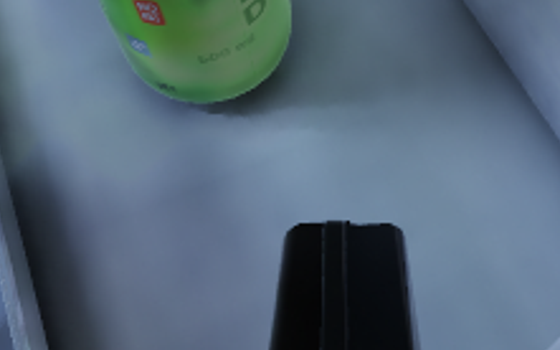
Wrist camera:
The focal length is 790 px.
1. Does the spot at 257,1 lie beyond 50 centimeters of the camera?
No.
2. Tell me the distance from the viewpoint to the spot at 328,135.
29.7 centimeters.
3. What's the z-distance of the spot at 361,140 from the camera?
29.4 centimeters.
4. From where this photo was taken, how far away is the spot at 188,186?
29.4 centimeters.
